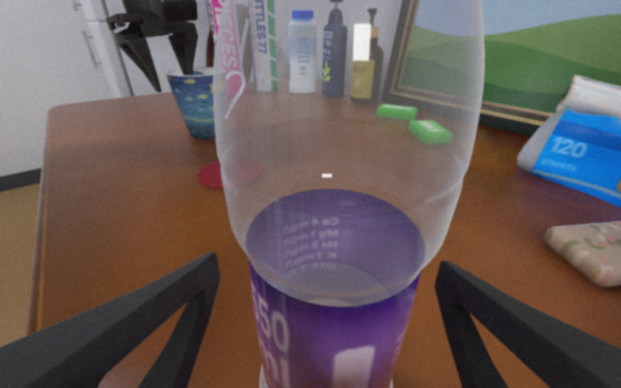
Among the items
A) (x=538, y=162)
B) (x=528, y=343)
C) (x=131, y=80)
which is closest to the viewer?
(x=528, y=343)

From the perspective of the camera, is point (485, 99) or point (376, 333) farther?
point (485, 99)

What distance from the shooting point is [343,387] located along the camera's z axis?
8.8 cm

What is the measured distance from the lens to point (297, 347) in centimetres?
8.1

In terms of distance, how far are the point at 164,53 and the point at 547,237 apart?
6.024 feet

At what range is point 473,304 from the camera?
8.7 centimetres

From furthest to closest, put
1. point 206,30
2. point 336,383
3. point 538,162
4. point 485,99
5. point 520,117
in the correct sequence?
point 206,30 > point 485,99 > point 520,117 > point 538,162 > point 336,383

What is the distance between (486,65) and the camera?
547 millimetres

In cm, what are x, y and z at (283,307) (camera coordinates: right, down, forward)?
(-0.7, 3.0, 7.5)

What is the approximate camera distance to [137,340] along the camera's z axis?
7.0 cm

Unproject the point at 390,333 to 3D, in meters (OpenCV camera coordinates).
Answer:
(0.023, 0.040, 0.081)

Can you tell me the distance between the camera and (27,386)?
0.04 meters

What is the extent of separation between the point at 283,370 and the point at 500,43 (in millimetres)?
652

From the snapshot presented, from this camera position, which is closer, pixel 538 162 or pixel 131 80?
pixel 538 162

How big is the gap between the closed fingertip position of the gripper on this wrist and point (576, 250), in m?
0.25

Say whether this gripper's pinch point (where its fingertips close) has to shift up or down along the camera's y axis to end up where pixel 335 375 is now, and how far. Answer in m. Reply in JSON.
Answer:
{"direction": "down", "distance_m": 0.023}

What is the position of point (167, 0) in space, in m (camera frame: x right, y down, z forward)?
(-0.163, -0.221, 0.324)

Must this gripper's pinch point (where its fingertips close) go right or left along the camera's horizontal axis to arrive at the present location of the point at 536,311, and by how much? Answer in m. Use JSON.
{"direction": "right", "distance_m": 0.050}

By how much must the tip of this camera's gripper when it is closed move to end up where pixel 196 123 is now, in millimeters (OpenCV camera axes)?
(-198, -148, 361)

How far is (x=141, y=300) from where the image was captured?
74 millimetres

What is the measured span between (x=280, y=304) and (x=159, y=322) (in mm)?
35

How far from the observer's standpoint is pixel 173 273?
92 mm

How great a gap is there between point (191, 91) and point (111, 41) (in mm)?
1380

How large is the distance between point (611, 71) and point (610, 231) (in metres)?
0.33

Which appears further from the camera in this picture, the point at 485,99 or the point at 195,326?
the point at 485,99

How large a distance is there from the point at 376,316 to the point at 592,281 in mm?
262

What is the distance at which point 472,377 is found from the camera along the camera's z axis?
0.09 meters
